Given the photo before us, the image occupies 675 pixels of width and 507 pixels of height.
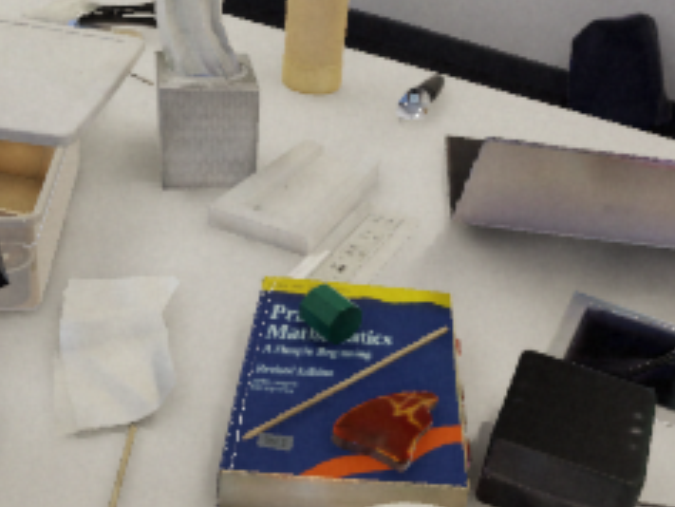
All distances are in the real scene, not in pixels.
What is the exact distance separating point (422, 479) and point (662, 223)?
0.481 meters

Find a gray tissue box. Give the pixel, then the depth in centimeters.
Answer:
(220, 146), 99.6 centimeters

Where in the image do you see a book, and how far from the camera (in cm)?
(280,368), 70.8 cm

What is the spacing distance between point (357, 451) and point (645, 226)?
493mm

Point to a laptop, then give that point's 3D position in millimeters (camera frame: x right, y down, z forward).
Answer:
(622, 212), at (319, -46, 912)

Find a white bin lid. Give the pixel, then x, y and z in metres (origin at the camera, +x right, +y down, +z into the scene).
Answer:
[41, 92], at (-0.309, -0.170, 0.922)

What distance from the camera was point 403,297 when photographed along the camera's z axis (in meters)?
0.799

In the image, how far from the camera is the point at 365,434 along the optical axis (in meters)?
0.639

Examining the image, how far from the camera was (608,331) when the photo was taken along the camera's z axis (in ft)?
2.808

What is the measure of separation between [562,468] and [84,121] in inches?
22.58

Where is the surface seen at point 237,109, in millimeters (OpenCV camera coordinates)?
(-111, -164, 974)

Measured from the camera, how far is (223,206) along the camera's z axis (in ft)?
3.101

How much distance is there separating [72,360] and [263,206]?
310 millimetres

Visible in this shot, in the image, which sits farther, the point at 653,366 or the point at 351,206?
the point at 351,206

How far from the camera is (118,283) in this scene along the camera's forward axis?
82.0cm

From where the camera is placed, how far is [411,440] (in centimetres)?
63.7

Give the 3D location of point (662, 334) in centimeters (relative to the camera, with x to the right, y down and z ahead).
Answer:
(34.3, 8.6, 85.9)

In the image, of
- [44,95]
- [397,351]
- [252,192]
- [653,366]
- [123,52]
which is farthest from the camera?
[123,52]

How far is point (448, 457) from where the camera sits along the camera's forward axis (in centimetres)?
63.6

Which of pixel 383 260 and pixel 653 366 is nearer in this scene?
pixel 653 366

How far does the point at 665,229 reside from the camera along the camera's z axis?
944mm
